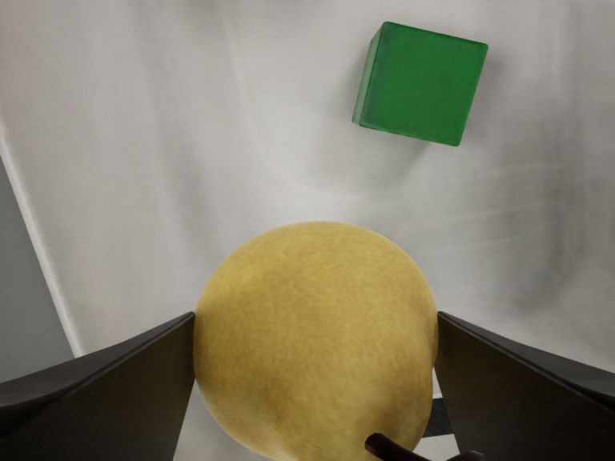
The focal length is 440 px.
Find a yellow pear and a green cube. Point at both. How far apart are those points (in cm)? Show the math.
Yellow pear: pixel (314, 334), depth ≈ 9.1 cm
Green cube: pixel (430, 72), depth ≈ 15.9 cm
Gap in the image plane ≈ 9.1 cm
Depth gap = 15.9 - 9.1 = 6.8 cm
Distance = sqrt(gap in the image plane^2 + depth gap^2) = sqrt(9.1^2 + 6.8^2) = 11.4 cm
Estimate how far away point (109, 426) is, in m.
0.074
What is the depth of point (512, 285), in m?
0.222
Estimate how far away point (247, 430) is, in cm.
10.6
